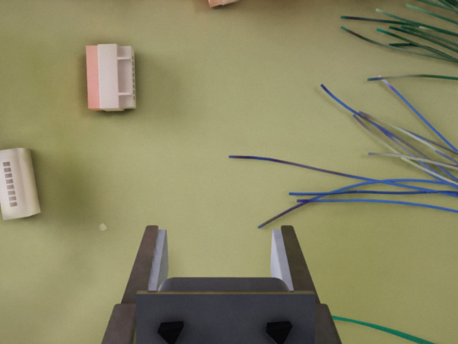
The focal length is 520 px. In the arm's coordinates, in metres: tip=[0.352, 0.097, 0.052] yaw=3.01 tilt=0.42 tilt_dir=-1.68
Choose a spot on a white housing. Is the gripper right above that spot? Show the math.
White housing: pixel (14, 181)
Going straight down, the gripper lands at: (219, 220)
Error right in the image ≈ -0.099 m
Error up in the image ≈ 0.021 m
Image right, in the arm's axes = (cos(yaw), sin(yaw)) = (cos(3.01), sin(3.01)) = (-0.991, 0.131)
Image up, in the arm's axes = (-sin(yaw), cos(yaw)) = (-0.131, -0.991)
Move = error right × image right + error up × image up = -0.099 × (-0.991, 0.131) + 0.021 × (-0.131, -0.991) = (0.095, -0.034) m
Target = tip + move = (0.352, 0.097) + (0.095, -0.034) = (0.447, 0.063) m
Length of the move = √(0.095² + (-0.034)²) = 0.101 m
Lined up (within 0.02 m)? 0.101 ≥ 0.02, so no
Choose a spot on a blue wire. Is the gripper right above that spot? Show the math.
Blue wire: pixel (328, 193)
Going straight down, the gripper lands at: (219, 220)
Error right in the image ≈ 0.055 m
Error up in the image ≈ 0.013 m
Image right, in the arm's axes = (cos(yaw), sin(yaw)) = (cos(3.01), sin(3.01)) = (-0.991, 0.131)
Image up, in the arm's axes = (-sin(yaw), cos(yaw)) = (-0.131, -0.991)
Move = error right × image right + error up × image up = 0.055 × (-0.991, 0.131) + 0.013 × (-0.131, -0.991) = (-0.056, -0.006) m
Target = tip + move = (0.352, 0.097) + (-0.056, -0.006) = (0.296, 0.091) m
Length of the move = √((-0.056)² + (-0.006)²) = 0.056 m
Lined up (within 0.02 m)? 0.056 ≥ 0.02, so no
